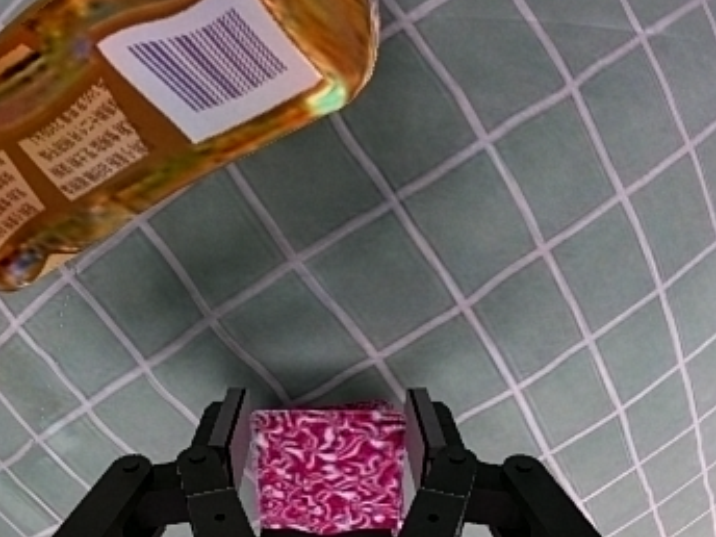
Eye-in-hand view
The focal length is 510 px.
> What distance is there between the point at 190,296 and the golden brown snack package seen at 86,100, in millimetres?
roughly 84 mm
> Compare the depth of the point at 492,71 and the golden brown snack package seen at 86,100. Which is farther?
The point at 492,71 is farther.
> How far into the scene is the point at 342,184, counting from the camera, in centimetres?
I'd say 16.8 cm.
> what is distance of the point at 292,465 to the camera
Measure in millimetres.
181 mm, roughly.
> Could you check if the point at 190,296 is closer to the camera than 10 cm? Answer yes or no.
No
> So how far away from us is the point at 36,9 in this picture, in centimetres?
Roughly 9.9 cm from the viewpoint.
